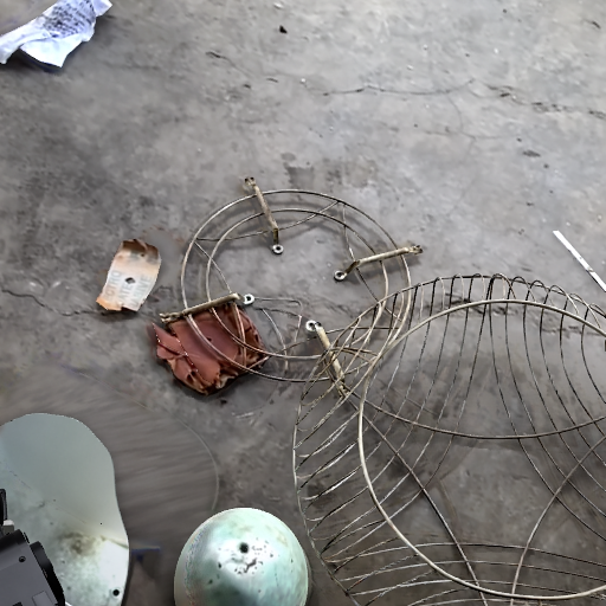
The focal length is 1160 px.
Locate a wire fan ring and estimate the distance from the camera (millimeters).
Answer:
(165, 317), 1143 millimeters

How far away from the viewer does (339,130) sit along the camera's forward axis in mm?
1314

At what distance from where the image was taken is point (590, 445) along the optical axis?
110.6cm

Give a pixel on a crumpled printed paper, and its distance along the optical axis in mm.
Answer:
(70, 18), 1337 mm

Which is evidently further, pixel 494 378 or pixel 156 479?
pixel 494 378

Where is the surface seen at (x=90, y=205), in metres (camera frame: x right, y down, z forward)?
(-0.225, -0.104, 1.227)

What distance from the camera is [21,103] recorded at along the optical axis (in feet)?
4.25

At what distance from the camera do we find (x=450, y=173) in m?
1.29

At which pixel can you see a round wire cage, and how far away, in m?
(395, 529), 0.935 m

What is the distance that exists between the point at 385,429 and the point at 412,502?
0.08 metres

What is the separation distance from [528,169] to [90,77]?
0.51 m

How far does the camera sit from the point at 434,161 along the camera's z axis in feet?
4.27

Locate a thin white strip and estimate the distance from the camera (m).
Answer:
(556, 232), 1.260 m

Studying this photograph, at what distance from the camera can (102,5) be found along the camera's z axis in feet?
4.52

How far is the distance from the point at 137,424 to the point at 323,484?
0.605 ft

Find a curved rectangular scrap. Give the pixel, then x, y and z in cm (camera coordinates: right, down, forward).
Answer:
(126, 266), at (-18.1, -3.7, 118.5)

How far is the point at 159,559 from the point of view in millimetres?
1025

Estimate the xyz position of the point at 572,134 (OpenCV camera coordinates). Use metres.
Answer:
(0.313, -0.196, 1.343)

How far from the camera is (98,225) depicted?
1.21 meters

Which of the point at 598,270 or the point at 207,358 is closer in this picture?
the point at 207,358

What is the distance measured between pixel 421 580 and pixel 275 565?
0.17 m

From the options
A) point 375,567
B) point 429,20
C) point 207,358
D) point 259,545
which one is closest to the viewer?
point 259,545
